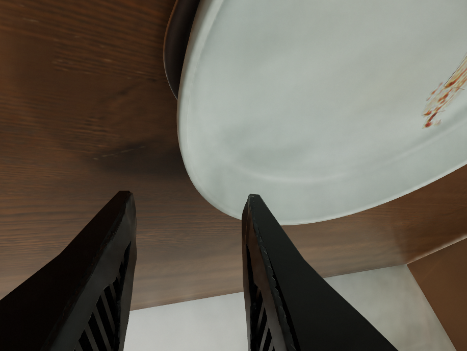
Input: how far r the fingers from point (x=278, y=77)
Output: 52 millimetres
